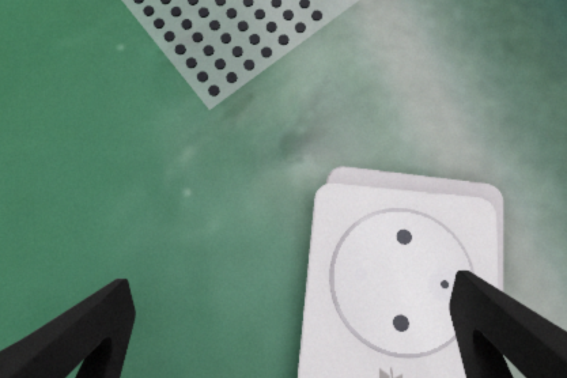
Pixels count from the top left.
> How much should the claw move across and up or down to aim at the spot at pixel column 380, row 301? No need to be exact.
Right 3 centimeters and down 3 centimeters.
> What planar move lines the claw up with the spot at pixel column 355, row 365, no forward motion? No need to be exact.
Right 2 centimeters and down 5 centimeters.
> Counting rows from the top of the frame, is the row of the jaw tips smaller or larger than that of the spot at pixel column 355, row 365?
Smaller.
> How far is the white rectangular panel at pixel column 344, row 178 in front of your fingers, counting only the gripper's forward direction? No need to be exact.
7 centimeters.
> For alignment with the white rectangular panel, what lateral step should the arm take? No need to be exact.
Right 2 centimeters.
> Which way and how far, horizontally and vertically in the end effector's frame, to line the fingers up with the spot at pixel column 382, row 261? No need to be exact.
Right 4 centimeters and down 2 centimeters.
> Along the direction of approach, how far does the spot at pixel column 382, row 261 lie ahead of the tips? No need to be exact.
4 centimeters.
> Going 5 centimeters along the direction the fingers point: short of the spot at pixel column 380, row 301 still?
No.
